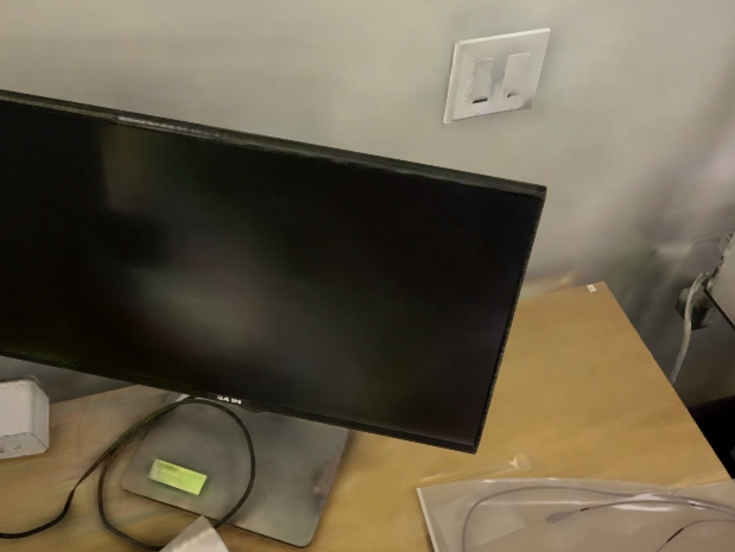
(1) From the camera, how far is the black cable seen at x=152, y=416? Tell me briefly.
Solution: About 110.7 cm from the camera.
(2) Let me know whether the yellow-green sticky note seen at x=166, y=475 is farther from the camera than 70 cm. Return a boolean.
Solution: True
(3) What's the distance from my viewpoint to the point at x=235, y=361? Tell me briefly.
Solution: Maybe 90.9 cm.
(4) The point at x=241, y=496 closer than the point at x=363, y=399? Return a boolean.
Solution: False
(5) So which is further, the point at x=439, y=181 or the point at x=652, y=370? Answer in a sentence.
Solution: The farther one is the point at x=652, y=370.
(6) If you measured straight from the point at x=363, y=399 to the point at x=652, y=370 with a ruler, what would you get? Answer in a sentence.
Solution: They're about 50.6 cm apart.
(7) closer to camera: the point at x=667, y=240 or the point at x=486, y=139? Tell me briefly.
Solution: Looks like the point at x=486, y=139.
